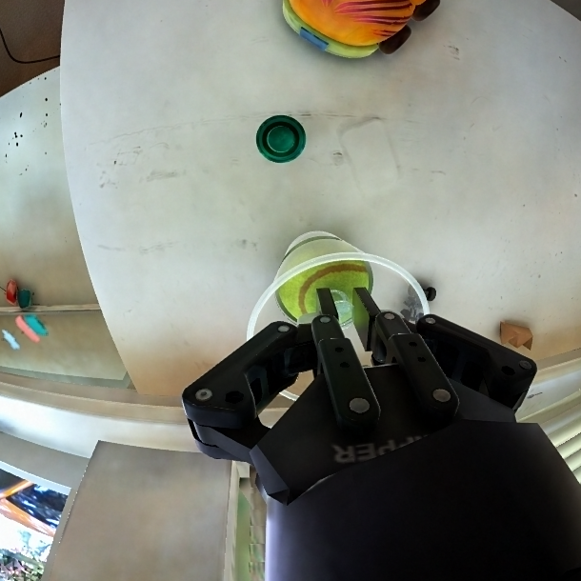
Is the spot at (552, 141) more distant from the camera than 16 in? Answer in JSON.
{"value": false}
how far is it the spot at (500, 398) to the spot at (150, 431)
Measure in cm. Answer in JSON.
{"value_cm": 26.9}
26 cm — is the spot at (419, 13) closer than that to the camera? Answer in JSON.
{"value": true}
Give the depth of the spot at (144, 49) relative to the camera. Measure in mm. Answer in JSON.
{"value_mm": 155}
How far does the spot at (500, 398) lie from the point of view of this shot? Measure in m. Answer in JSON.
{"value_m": 0.085}
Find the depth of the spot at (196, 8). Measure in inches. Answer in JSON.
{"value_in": 5.6}
